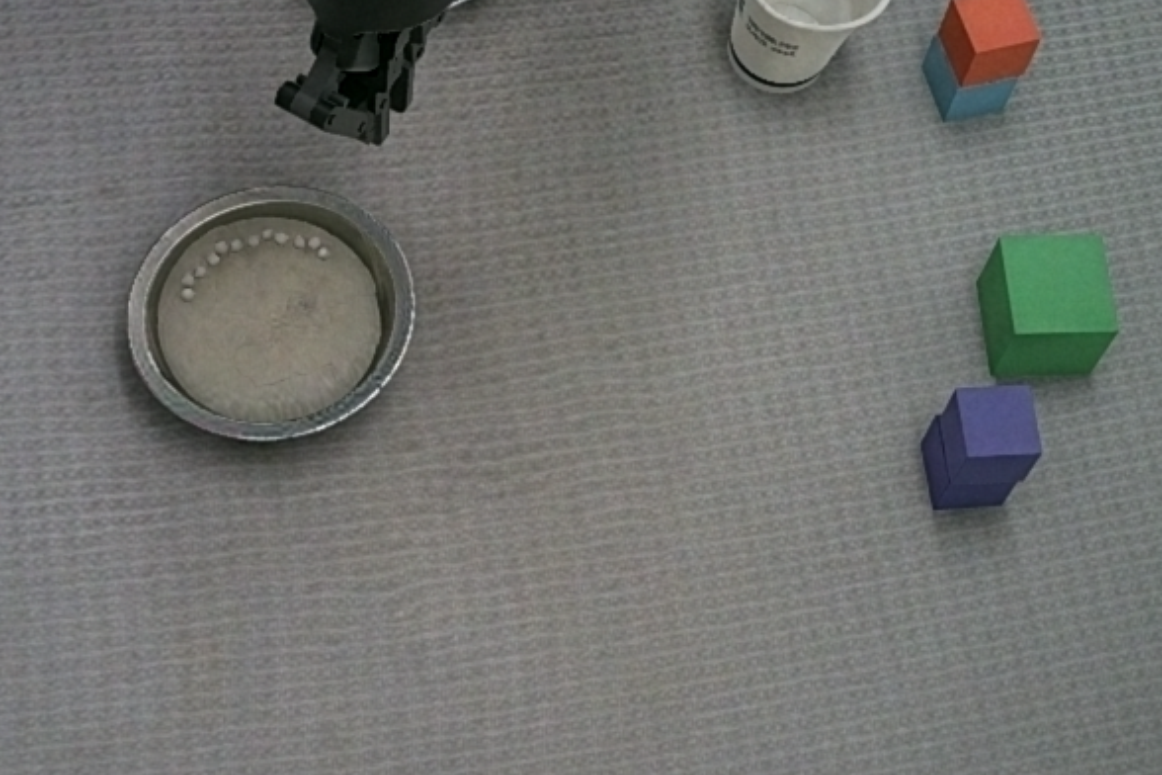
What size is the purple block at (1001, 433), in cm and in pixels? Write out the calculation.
True span ≈ 4.7 cm
Edges: (942, 437), (1039, 431)
Apparent span = sqrt((1039 - 942)^2 + (437 - 431)^2) = 97 px
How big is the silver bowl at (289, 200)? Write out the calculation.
True span ≈ 13.6 cm
Edges: (126, 311), (414, 311)
Apparent span = 414 - 126 = 288 px
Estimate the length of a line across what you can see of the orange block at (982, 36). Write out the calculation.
True span ≈ 4.9 cm
Edges: (943, 45), (1035, 24)
Apparent span = sqrt((1035 - 943)^2 + (45 - 24)^2) = 94 px
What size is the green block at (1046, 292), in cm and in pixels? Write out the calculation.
True span ≈ 7.1 cm
Edges: (1045, 235), (1048, 375)
Apparent span = sqrt((1048 - 1045)^2 + (375 - 235)^2) = 140 px
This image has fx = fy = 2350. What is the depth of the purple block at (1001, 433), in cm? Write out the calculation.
Distance from the camera = focal length * true span / apparent span = 2350 * 4.7 / 97 = 113.9 cm
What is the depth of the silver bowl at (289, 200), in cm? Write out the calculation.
Distance from the camera = focal length * true span / apparent span = 2350 * 13.6 / 288 = 111.0 cm
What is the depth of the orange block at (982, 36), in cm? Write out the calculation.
Distance from the camera = focal length * true span / apparent span = 2350 * 4.9 / 94 = 122.5 cm
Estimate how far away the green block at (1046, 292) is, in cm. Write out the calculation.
Distance from the camera = focal length * true span / apparent span = 2350 * 7.1 / 140 = 119.2 cm
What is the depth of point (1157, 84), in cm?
124.3
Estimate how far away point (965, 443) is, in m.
1.064
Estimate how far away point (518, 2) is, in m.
1.245
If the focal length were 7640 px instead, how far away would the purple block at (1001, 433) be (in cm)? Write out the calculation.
Distance from the camera = focal length * true span / apparent span = 7640 * 4.7 / 97 = 370.2 cm
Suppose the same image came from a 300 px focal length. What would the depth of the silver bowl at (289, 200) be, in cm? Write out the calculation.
Distance from the camera = focal length * true span / apparent span = 300 * 13.6 / 288 = 14.2 cm
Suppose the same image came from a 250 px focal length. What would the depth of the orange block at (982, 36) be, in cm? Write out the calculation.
Distance from the camera = focal length * true span / apparent span = 250 * 4.9 / 94 = 13.0 cm
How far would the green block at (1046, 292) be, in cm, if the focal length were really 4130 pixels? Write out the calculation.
Distance from the camera = focal length * true span / apparent span = 4130 * 7.1 / 140 = 209.4 cm
